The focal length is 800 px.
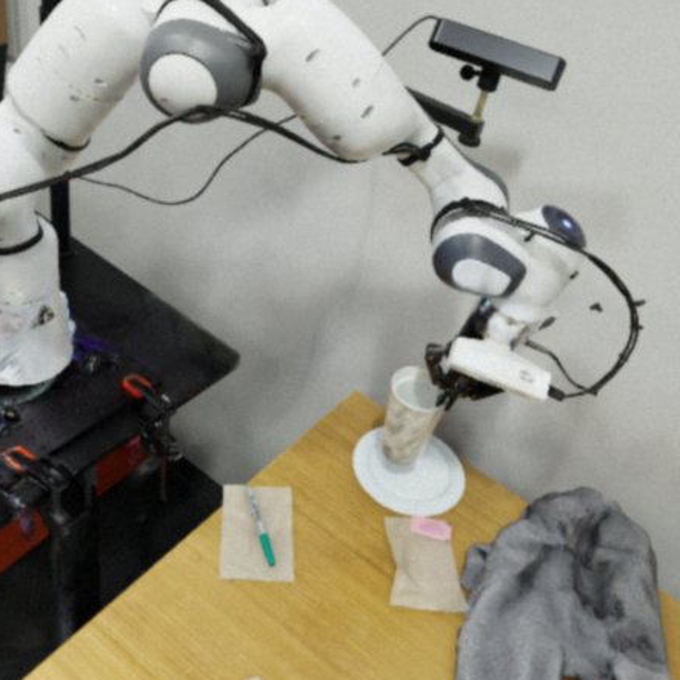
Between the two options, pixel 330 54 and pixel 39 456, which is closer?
pixel 330 54

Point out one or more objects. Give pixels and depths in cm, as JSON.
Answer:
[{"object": "pink packet", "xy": [443, 533], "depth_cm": 123.7}, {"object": "brown napkin", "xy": [430, 577], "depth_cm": 117.4}, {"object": "grey garment", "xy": [599, 593], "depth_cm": 120.0}, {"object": "mottled cup", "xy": [405, 425], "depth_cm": 118.8}]

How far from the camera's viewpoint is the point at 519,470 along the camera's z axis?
1518 mm

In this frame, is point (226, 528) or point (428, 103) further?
point (226, 528)

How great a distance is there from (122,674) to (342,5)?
3.399 ft

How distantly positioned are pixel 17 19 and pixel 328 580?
1439 mm

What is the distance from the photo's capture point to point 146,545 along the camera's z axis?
6.579 ft

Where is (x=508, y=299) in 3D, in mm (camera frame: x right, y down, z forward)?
(209, -51, 1000)

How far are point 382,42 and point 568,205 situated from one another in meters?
0.395

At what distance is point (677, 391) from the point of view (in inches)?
49.28

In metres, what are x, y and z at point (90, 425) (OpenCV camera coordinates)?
(-0.369, 0.126, 1.188)

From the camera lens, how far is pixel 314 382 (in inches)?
69.22

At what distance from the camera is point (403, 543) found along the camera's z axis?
47.60 inches

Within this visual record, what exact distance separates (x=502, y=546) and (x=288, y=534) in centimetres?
31.1

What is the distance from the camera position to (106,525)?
2025mm

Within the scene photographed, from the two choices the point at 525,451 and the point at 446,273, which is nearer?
the point at 446,273

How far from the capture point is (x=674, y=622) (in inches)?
47.45

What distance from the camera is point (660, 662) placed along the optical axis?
1129 mm
